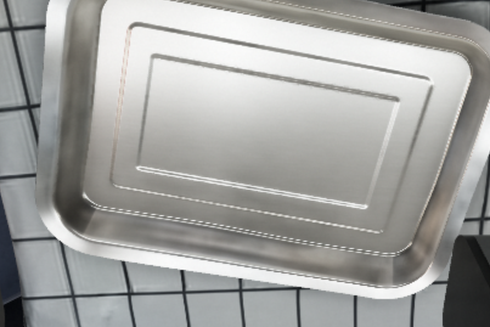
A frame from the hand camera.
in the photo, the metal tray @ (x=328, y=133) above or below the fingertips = Above
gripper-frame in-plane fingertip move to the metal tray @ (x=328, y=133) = Right by 5.6 cm, down by 12.0 cm
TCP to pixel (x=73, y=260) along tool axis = 28.6 cm
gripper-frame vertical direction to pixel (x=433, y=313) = Down
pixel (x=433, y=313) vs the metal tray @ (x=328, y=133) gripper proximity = The metal tray
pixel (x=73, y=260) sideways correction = Left by 10.7 cm
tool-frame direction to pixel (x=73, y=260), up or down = Down
